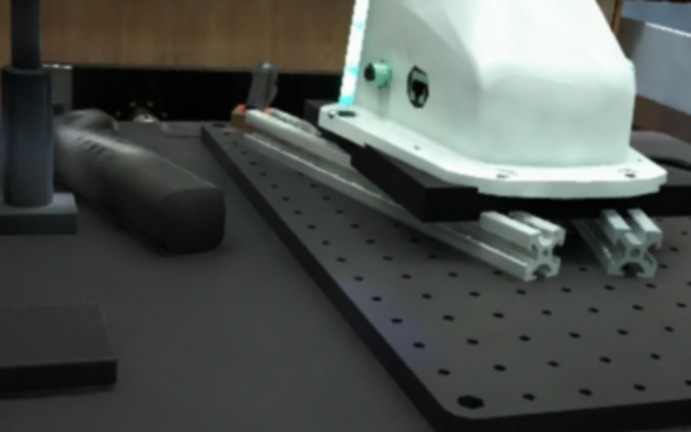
pixel (211, 346) vs pixel (582, 17) closest: Pixel (211, 346).
pixel (22, 158) to pixel (288, 401) depth separation: 0.143 m.
depth at pixel (115, 363): 0.403 m.
sensor-to-pixel (490, 326) distance: 0.469 m.
depth to pixel (186, 404): 0.401 m.
3D distance between pixel (115, 363) and pixel (186, 404): 0.032 m.
